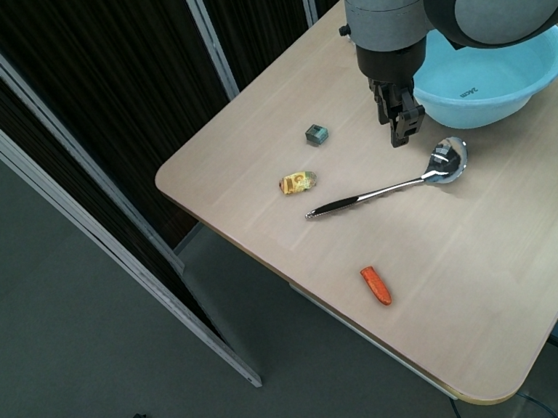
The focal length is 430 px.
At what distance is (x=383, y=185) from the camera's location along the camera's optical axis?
0.69 m

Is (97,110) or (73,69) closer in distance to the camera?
(73,69)

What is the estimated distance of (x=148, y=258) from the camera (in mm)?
993

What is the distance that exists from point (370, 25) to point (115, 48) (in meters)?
0.85

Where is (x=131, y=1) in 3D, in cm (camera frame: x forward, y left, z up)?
(104.7, 36.1, 51.1)

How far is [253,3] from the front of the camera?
1411 mm

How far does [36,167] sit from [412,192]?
1.729 feet

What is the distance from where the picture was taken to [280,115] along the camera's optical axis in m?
0.86

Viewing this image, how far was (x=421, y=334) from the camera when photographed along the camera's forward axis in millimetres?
542

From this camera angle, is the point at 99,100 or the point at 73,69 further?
the point at 99,100

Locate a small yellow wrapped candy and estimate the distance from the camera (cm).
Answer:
(303, 181), 72.7 cm

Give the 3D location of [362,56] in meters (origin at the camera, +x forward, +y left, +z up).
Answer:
(0.463, -0.090, 0.165)

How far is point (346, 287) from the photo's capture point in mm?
606

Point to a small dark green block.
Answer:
[317,137]

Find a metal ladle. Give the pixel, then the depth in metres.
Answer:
(443, 171), 0.670 metres

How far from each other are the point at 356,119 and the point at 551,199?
1.138 feet

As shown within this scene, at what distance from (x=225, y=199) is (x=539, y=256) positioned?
1.608 ft

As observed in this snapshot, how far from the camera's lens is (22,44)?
0.90m

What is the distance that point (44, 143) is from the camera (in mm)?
793
